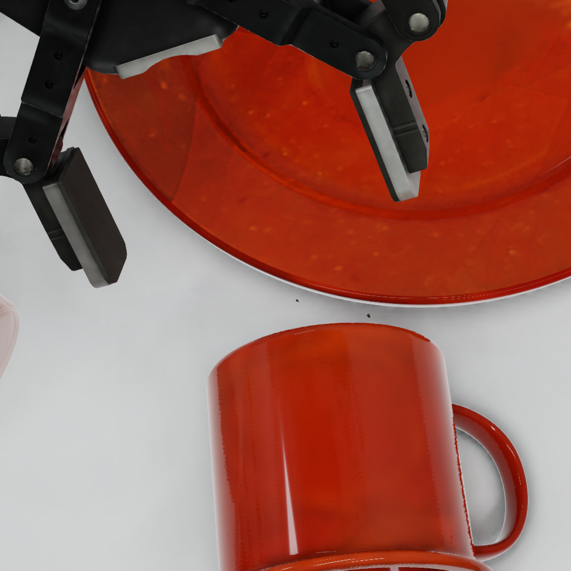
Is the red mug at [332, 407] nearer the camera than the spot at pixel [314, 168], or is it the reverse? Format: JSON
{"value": "red mug at [332, 407]"}
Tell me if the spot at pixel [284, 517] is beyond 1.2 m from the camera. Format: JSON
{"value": false}
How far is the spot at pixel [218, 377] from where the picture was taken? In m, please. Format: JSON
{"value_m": 0.546}
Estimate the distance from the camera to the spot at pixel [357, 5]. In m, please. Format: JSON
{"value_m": 0.459}
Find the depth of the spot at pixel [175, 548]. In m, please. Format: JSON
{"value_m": 0.592}
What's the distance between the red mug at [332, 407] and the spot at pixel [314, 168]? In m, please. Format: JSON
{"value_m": 0.127}
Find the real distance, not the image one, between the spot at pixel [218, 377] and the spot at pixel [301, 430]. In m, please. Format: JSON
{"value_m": 0.042}
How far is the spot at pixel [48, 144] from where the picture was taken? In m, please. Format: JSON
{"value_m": 0.471}
